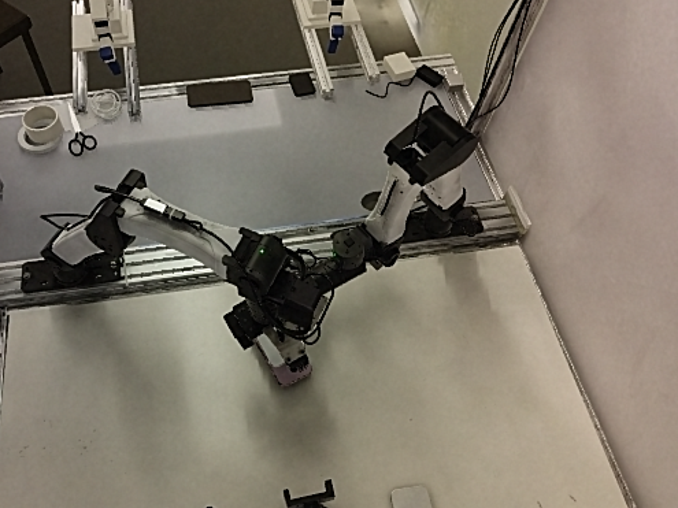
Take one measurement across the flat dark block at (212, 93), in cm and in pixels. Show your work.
Real size ≈ 16.8 cm
Opposite edges: (186, 96), (251, 91)
Size in the image = √((251 - 186)² + (96 - 91)²) = 65 px
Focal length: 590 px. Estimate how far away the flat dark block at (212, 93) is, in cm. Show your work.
Depth = focal length · real size / size in the image = 590 · 16.8 / 65 = 152.5 cm
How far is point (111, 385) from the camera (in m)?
1.141
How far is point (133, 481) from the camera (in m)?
1.052
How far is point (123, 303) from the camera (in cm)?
123.1
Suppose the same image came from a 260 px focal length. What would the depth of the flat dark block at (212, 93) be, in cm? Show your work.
Depth = focal length · real size / size in the image = 260 · 16.8 / 65 = 67.2 cm
